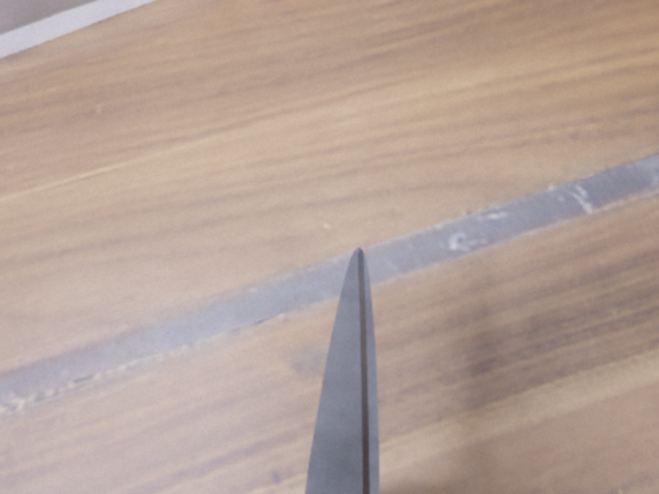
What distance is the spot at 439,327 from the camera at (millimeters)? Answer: 301 millimeters
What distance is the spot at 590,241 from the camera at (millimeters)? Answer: 316 millimeters
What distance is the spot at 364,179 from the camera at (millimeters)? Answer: 337 millimeters
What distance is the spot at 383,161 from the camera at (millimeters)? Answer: 341 millimeters
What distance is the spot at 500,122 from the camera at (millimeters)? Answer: 348 millimeters
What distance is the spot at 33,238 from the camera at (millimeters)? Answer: 331 millimeters
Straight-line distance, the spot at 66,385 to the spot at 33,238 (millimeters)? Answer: 74 millimeters
